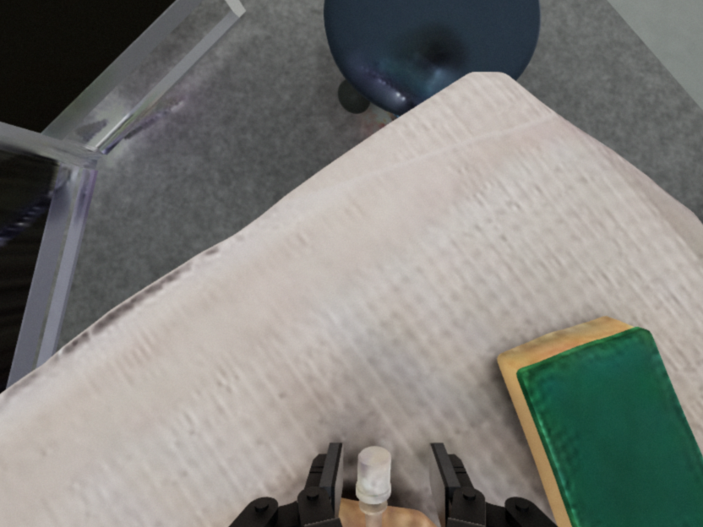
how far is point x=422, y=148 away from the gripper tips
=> 16.9 cm.
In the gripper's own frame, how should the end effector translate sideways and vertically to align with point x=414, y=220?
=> Right: 1.7 cm, then up: 12.5 cm.
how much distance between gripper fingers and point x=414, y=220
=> 12.7 cm.
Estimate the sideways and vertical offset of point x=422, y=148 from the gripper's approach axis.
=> Right: 2.2 cm, then up: 16.7 cm.
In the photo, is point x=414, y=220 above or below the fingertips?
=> Above.
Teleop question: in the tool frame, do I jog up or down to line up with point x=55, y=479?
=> Down.
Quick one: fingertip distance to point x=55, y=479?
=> 17.6 cm.
